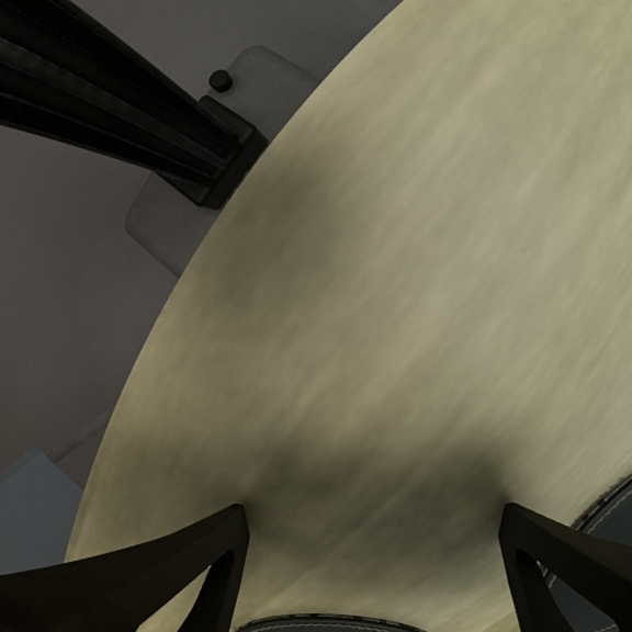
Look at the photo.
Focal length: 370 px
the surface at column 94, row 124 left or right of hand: left
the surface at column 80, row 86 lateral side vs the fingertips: left
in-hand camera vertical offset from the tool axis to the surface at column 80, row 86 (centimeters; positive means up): +21.9
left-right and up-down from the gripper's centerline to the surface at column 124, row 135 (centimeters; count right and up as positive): -24.8, +20.9
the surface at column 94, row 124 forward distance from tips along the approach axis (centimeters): 17.9
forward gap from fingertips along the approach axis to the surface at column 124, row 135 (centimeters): 22.7
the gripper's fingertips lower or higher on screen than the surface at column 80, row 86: lower
